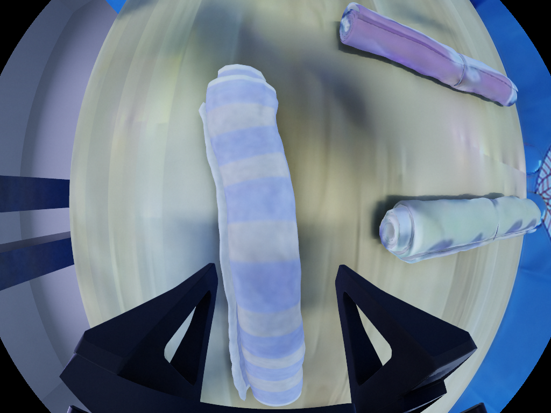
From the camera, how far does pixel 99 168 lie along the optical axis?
149mm

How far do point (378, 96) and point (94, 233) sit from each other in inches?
11.39

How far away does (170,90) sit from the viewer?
0.146 m

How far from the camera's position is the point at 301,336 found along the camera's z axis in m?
0.123

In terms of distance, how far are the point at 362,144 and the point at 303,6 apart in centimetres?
15.8

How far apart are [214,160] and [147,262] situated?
0.348ft

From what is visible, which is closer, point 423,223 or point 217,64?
point 423,223

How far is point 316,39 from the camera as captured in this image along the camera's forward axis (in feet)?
0.468

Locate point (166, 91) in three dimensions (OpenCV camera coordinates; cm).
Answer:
(-9.4, -10.0, 14.6)

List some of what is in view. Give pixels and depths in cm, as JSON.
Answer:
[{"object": "pink rolled towel", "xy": [440, 57], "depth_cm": 11.2}, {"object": "green patterned rolled towel", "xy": [462, 226], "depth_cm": 11.4}]

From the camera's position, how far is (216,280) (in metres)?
0.106

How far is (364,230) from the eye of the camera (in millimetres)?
150

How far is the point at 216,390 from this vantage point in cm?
15.8

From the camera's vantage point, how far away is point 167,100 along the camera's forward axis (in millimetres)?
146

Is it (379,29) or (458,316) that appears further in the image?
(458,316)

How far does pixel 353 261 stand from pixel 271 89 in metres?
0.135

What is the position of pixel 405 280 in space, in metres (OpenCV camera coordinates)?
(0.114, 0.065, 0.151)
